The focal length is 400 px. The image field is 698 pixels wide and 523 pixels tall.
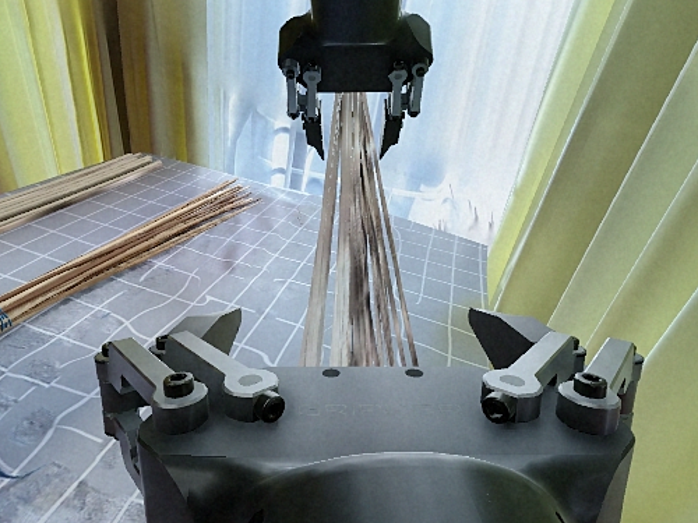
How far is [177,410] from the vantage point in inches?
2.73

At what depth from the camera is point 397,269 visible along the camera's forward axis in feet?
0.88

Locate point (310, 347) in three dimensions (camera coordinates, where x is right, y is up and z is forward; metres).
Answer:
(-0.023, -0.051, 0.234)

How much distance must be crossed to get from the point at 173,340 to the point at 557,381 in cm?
9.5

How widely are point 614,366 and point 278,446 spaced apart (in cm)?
7.3

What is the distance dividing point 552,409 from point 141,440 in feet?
0.26

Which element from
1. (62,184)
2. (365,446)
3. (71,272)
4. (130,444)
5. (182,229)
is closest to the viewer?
(365,446)

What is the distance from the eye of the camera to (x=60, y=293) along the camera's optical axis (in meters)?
0.42

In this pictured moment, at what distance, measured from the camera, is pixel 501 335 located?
145mm

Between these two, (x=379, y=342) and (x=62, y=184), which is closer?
(x=379, y=342)

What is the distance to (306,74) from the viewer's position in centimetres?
24.4

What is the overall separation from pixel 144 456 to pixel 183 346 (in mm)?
30

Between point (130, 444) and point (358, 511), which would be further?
point (130, 444)

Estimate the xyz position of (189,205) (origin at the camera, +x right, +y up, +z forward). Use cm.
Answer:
(-24.7, 8.5, 61.1)

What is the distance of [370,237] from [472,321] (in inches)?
5.44

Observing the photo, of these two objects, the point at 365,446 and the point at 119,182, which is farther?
the point at 119,182

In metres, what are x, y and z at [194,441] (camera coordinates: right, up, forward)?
(-0.027, -0.032, 0.069)

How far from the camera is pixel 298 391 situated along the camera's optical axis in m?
0.09

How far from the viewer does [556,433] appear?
75 millimetres

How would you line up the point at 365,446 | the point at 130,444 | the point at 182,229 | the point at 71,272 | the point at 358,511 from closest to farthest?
the point at 358,511 → the point at 365,446 → the point at 130,444 → the point at 71,272 → the point at 182,229

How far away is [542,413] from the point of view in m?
0.08

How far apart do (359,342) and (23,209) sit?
0.58 metres

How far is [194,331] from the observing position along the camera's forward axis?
0.13 m
